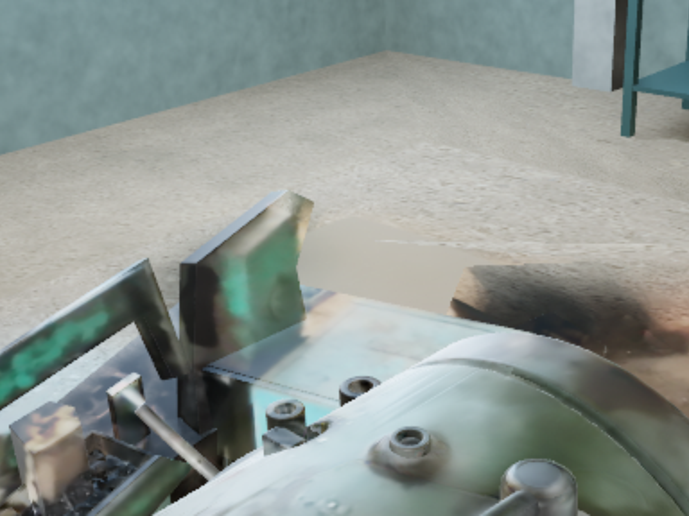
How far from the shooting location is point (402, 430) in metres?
0.287

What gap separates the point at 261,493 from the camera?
0.914 ft

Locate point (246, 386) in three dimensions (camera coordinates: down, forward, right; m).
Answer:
(0.262, 2.031, -0.200)

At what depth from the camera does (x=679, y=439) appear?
0.307 m

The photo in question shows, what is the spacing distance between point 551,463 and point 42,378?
1.646 meters

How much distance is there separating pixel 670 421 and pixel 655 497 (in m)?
0.031

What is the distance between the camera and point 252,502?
274 millimetres

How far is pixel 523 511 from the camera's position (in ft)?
0.738

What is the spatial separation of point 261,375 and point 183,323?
8.32 inches

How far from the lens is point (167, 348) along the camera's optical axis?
79.46 inches

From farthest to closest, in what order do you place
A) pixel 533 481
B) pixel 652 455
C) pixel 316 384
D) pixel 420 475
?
pixel 316 384
pixel 652 455
pixel 420 475
pixel 533 481

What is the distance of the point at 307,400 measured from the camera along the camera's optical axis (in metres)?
1.958

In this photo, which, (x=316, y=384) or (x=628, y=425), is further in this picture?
(x=316, y=384)

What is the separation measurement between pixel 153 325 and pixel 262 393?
0.853 ft

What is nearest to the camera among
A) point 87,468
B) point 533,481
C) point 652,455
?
point 533,481

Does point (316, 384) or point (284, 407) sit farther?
point (316, 384)

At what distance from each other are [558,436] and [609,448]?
0.051 ft

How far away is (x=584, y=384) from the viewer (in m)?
0.319

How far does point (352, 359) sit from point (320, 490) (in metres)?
1.810

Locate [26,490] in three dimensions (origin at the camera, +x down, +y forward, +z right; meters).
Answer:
(0.433, 1.853, -0.593)

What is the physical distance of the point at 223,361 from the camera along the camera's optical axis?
2.106 metres

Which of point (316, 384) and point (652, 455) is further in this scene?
point (316, 384)

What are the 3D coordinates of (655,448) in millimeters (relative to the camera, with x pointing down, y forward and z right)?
(58, 302, 95)
